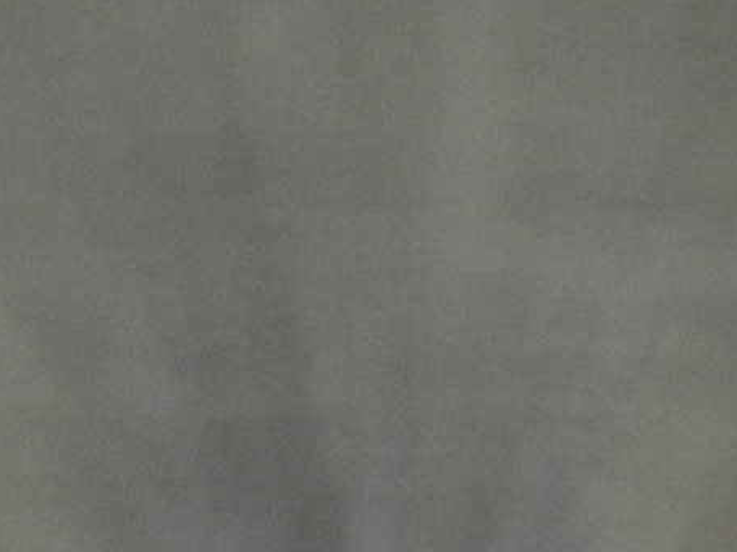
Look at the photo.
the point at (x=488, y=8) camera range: 0.071m.
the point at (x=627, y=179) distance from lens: 0.081m.
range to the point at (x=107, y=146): 0.081m.
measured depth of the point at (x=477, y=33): 0.073m.
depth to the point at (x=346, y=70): 0.075m.
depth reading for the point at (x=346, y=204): 0.084m.
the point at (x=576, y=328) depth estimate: 0.092m.
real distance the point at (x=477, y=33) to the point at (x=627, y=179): 0.024m.
